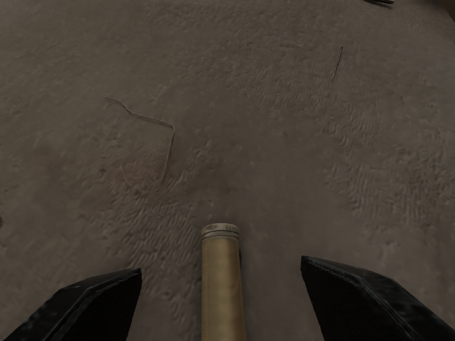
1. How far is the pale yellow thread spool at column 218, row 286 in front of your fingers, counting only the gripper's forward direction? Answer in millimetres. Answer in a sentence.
The axial distance from the jaws to the pale yellow thread spool at column 218, row 286 is 8 millimeters.
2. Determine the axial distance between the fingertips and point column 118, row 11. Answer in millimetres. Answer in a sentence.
Projected onto the approach axis, the distance from the fingertips to point column 118, row 11 comes to 162 millimeters.
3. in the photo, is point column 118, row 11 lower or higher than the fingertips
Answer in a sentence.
In the photo, point column 118, row 11 appears higher than the fingertips.
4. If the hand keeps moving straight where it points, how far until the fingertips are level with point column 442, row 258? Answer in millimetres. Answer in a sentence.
Measured along the approach axis, the fingertips are short of point column 442, row 258 by 19 millimeters.
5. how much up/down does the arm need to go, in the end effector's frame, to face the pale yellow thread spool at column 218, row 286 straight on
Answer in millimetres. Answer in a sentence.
On the wrist cam picture, the pale yellow thread spool at column 218, row 286 is away from where the fingers aim, vertically, by 11 millimeters down.
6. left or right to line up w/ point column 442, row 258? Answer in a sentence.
With respect to the fingers, point column 442, row 258 is located on the right.
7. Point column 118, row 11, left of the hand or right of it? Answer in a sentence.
To line up with point column 118, row 11, the gripper must shift left.
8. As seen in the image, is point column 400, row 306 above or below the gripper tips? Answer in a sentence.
Point column 400, row 306 appears below the gripper tips in the image.
